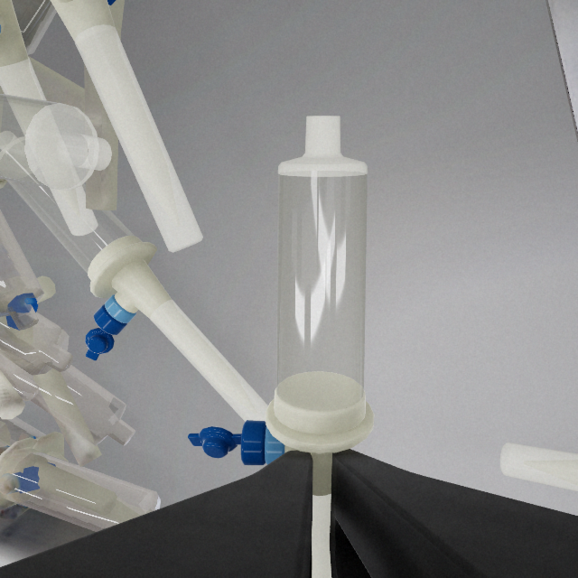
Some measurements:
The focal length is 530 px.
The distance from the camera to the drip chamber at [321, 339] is 78 mm.
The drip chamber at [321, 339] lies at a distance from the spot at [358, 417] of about 16 mm.
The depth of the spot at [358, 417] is 84 mm.
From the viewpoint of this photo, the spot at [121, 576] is 28 mm away.
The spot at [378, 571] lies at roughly 52 mm from the camera.
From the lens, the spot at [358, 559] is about 81 mm away.
